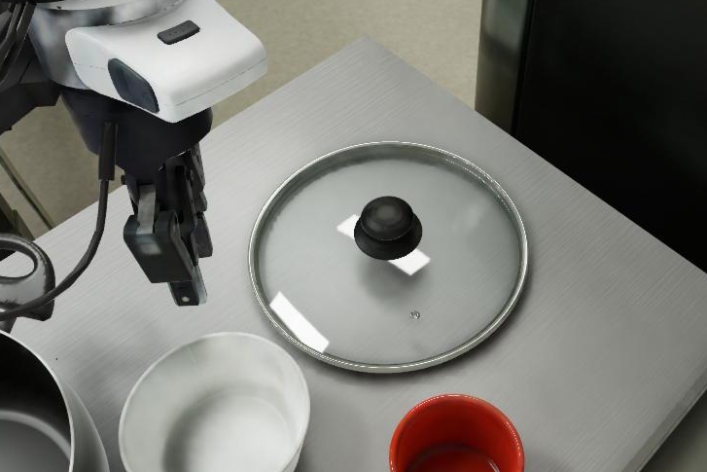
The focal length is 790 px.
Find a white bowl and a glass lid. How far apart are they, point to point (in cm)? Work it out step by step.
White bowl: pixel (244, 450), depth ≈ 59.6 cm
Glass lid: pixel (403, 274), depth ≈ 66.5 cm
Gap across the image ≈ 17.4 cm
Depth gap = 66.5 − 59.6 = 6.9 cm
Straight-line distance = √(gap across the image² + depth gap²) = √(17.4² + 6.9²) = 18.7 cm
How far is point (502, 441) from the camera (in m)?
0.559
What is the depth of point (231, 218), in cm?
72.9
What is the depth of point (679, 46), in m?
0.696
